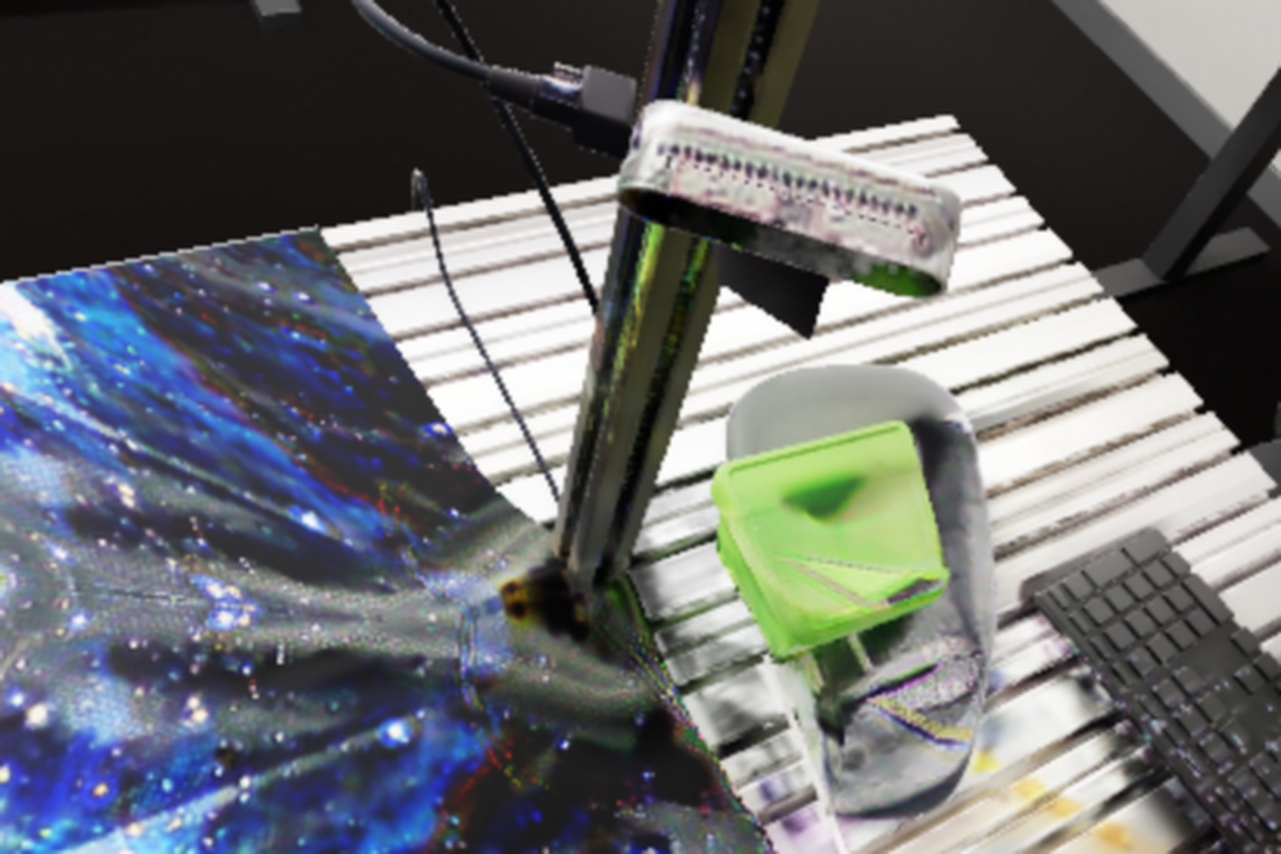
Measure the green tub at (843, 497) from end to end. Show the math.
True span ~ 11.7 cm
Edges: (726, 571), (932, 514)
Span in the image = sqrt((932 - 726)**2 + (571 - 514)**2) = 214 px
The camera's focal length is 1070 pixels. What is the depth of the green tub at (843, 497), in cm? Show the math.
Distance = focal length * true span / span in the image = 1070 * 11.7 / 214 = 58.5 cm
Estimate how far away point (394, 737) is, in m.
0.525
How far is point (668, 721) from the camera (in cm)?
55.8
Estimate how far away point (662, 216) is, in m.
0.280
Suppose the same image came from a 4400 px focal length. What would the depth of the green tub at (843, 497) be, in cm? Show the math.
Distance = focal length * true span / span in the image = 4400 * 11.7 / 214 = 240.6 cm
